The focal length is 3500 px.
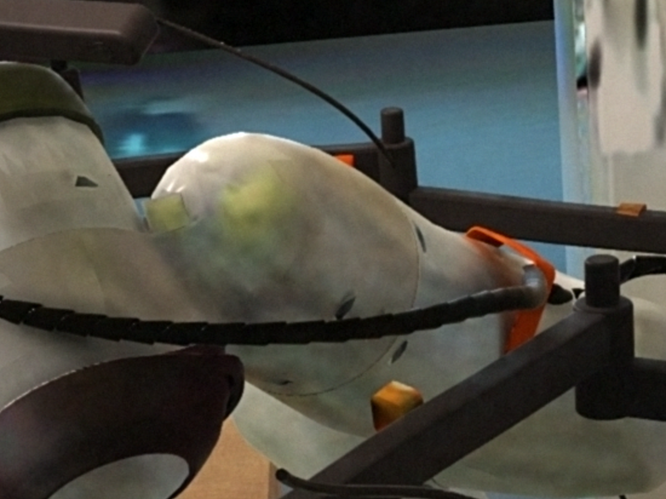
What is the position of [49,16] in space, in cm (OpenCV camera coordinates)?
(-19.1, -15.7, 235.2)

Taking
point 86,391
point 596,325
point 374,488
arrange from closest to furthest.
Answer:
point 374,488
point 86,391
point 596,325

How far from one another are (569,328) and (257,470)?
4.250 feet

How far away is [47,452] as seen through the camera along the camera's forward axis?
1.458 m

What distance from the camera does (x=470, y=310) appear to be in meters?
1.524

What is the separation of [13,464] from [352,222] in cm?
19.5

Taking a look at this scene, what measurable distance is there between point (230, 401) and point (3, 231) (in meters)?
0.130

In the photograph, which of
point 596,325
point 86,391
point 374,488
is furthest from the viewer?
point 596,325

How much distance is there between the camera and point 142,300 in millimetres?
1492

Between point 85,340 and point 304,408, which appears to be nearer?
point 85,340

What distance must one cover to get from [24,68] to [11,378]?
153 millimetres

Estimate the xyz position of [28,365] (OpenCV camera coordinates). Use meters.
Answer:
(-0.128, 0.049, 1.468)

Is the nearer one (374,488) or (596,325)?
(374,488)

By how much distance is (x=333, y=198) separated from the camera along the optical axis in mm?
1543

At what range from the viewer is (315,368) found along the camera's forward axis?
157.9 cm

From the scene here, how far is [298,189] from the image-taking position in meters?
1.530

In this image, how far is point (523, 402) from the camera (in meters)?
1.532

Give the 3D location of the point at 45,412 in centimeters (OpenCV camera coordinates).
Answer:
(-12.0, 6.8, 145.9)

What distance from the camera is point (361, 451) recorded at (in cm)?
144.0

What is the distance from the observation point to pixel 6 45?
2375 millimetres

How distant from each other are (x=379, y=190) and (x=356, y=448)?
0.624 feet

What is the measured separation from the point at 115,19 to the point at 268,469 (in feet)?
2.063

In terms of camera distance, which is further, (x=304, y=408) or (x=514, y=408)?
(x=304, y=408)
